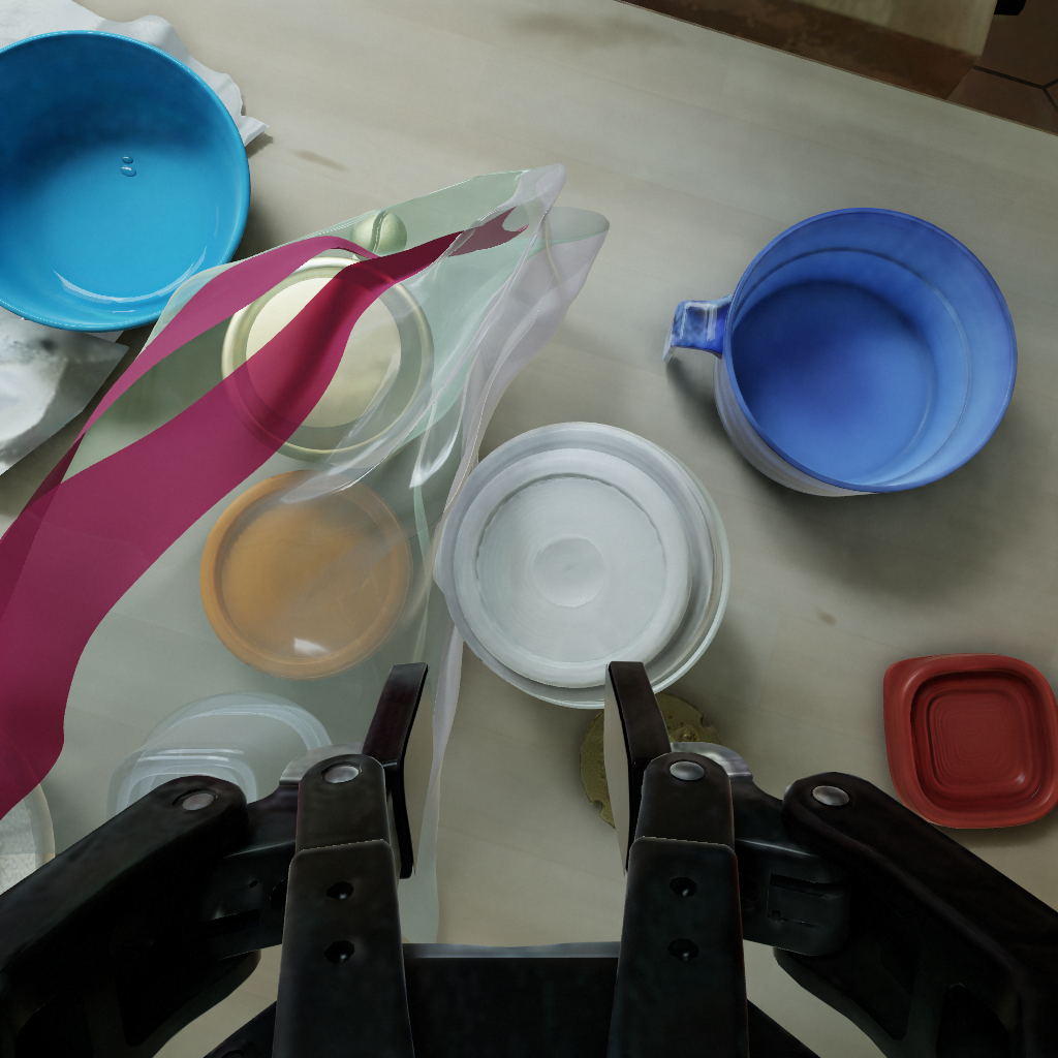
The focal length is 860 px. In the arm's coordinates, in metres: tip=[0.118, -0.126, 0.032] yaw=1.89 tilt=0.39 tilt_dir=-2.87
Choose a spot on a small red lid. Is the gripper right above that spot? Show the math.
Small red lid: at (974, 726)
Where the gripper would land: (515, 675)
Error right in the picture ≈ 0.185 m
Error up in the picture ≈ -0.023 m
Picture right, in the arm's axes = (cos(yaw), sin(yaw)) = (cos(1.89), sin(1.89)) = (-0.314, 0.949)
Picture up, in the arm's axes = (-sin(yaw), cos(yaw)) = (-0.949, -0.314)
Move = error right * picture right + error up * picture up = 0.185 * (-0.314, 0.949) + (-0.023) * (-0.949, -0.314) = (-0.036, 0.183) m
Goal = tip + move = (0.118, -0.126) + (-0.036, 0.183) = (0.082, 0.057) m
Distance to move = sqrt((-0.036)^2 + 0.183^2) = 0.187 m
Lined up (within 0.02 m)? 0.187 >= 0.02, so no
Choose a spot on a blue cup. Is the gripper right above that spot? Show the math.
Blue cup: at (906, 389)
Where the gripper would land: (515, 675)
Error right in the picture ≈ 0.166 m
Error up in the picture ≈ 0.117 m
Picture right, in the arm's axes = (cos(yaw), sin(yaw)) = (cos(1.89), sin(1.89)) = (-0.314, 0.949)
Picture up, in the arm's axes = (-sin(yaw), cos(yaw)) = (-0.949, -0.314)
Move = error right * picture right + error up * picture up = 0.166 * (-0.314, 0.949) + 0.117 * (-0.949, -0.314) = (-0.163, 0.121) m
Goal = tip + move = (0.118, -0.126) + (-0.163, 0.121) = (-0.045, -0.005) m
Distance to move = sqrt((-0.163)^2 + 0.121^2) = 0.203 m
Lined up (within 0.02 m)? 0.203 >= 0.02, so no
